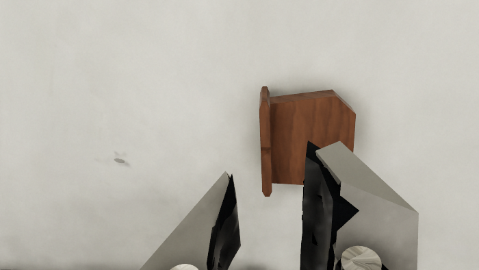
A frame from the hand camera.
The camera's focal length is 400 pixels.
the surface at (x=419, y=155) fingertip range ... 2.8in
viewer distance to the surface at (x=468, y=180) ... 6.5in
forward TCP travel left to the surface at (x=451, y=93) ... 1.4in
